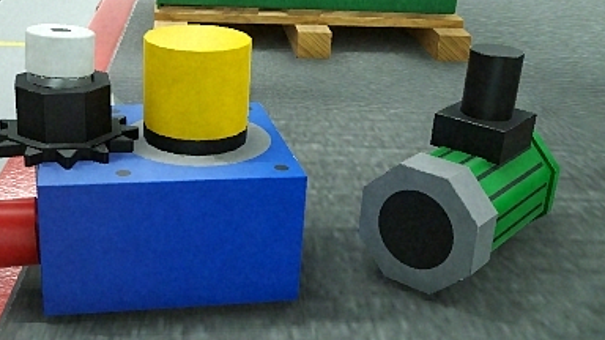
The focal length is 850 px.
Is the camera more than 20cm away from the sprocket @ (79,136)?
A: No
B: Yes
B
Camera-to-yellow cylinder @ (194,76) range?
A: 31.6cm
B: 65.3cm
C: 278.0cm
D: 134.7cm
A
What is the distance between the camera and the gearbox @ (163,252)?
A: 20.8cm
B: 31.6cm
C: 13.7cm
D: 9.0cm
B
